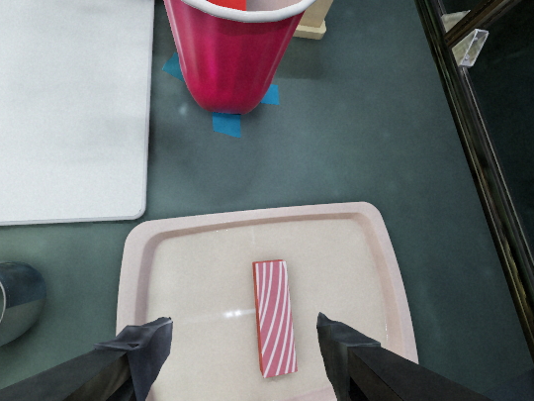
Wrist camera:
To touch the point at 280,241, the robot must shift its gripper 3 cm to the right, 0 cm up and 9 cm forward.
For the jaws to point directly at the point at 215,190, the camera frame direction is up.
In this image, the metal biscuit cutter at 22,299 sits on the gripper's left.
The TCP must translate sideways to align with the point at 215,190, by 3 cm to the left.
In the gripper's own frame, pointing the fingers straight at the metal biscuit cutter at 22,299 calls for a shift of 13 cm to the left and 1 cm down.
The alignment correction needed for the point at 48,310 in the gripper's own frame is 13 cm to the left and 3 cm down.
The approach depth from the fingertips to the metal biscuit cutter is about 3 cm.
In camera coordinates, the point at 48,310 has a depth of 15 cm.
